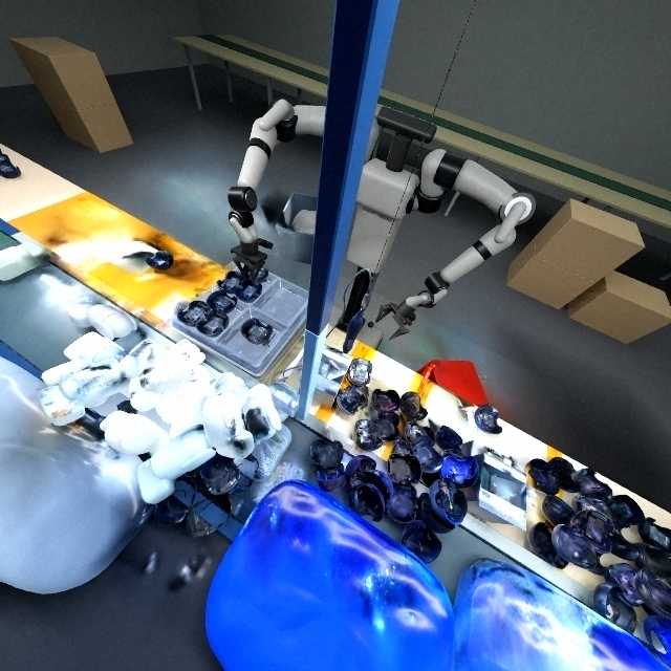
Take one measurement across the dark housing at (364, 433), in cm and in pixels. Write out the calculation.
Actual span: about 10.6 cm
Edges: (360, 419), (371, 451)
Span in pixels = sqrt((371 - 360)^2 + (451 - 419)^2) = 34 px
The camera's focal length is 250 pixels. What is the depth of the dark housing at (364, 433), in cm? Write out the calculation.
Distance from the camera = focal length * actual span / span in pixels = 250 * 10.6 / 34 = 77.9 cm
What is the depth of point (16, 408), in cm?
63.6
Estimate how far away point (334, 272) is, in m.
0.313
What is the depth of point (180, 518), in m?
0.639
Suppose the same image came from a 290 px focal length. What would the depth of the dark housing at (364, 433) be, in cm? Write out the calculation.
Distance from the camera = focal length * actual span / span in pixels = 290 * 10.6 / 34 = 90.4 cm
